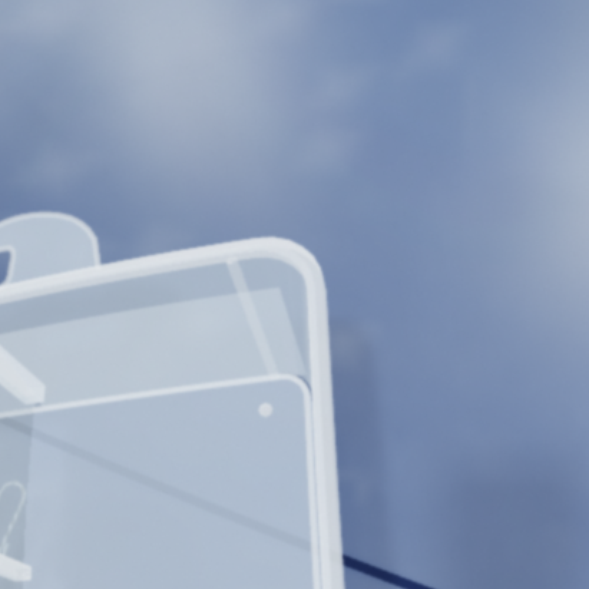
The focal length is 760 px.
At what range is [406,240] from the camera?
0.633 ft

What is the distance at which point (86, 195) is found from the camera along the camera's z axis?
221 millimetres

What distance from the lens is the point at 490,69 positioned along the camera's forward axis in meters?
0.218

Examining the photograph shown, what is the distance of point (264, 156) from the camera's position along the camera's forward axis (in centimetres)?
21.5

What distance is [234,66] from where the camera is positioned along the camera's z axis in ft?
0.775

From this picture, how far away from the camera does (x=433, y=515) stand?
15.7cm

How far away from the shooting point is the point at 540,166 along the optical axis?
19.8 centimetres

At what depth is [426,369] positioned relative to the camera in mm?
175

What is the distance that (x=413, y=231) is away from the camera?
0.194m

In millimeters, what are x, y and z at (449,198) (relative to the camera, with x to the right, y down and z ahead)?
(40, -26, 197)
